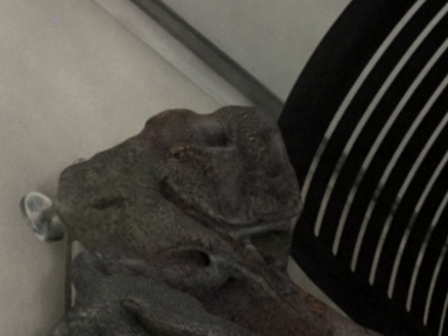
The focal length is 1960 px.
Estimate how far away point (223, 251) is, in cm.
176.6
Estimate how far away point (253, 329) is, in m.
1.83
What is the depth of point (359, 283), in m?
2.05
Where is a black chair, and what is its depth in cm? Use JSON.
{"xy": [355, 30], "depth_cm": 210.3}
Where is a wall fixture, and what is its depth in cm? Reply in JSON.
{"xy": [50, 223], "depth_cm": 185.5}
